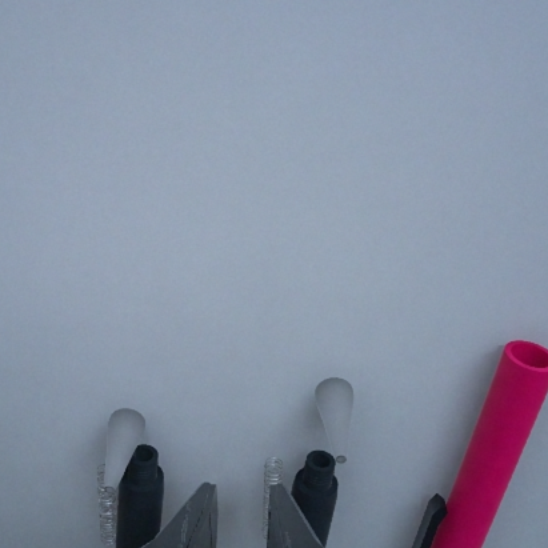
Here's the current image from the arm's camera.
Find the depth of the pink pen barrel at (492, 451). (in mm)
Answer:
140 millimetres
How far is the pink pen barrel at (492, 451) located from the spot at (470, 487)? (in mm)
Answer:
11 millimetres
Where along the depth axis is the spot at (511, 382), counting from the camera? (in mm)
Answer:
133 millimetres
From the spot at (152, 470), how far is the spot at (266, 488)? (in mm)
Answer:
25 millimetres
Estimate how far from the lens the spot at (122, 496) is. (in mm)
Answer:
149 millimetres
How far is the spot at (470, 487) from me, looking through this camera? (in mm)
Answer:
147 millimetres
